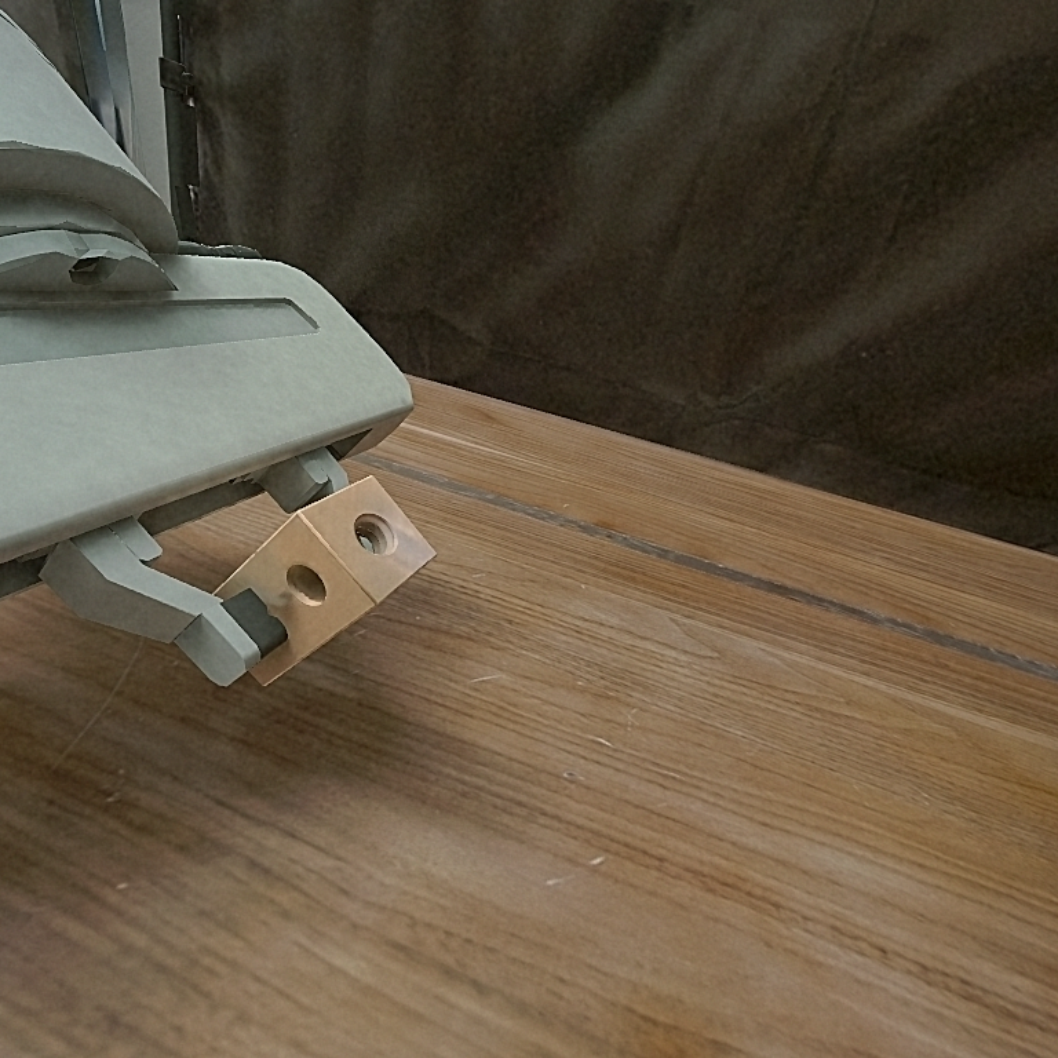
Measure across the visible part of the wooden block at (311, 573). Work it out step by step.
Real span: about 3.0 cm
Endpoints: (277, 530), (352, 623)
Span in the image = sqrt((352 - 277)^2 + (623 - 530)^2) = 119 px
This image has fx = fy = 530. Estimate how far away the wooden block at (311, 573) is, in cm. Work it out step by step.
Depth = focal length * real span / span in the image = 530 * 3.0 / 119 = 13.4 cm
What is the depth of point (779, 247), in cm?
55.0
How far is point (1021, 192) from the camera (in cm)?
48.3
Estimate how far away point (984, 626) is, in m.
0.40
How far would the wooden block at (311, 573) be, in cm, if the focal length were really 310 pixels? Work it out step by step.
Depth = focal length * real span / span in the image = 310 * 3.0 / 119 = 7.8 cm
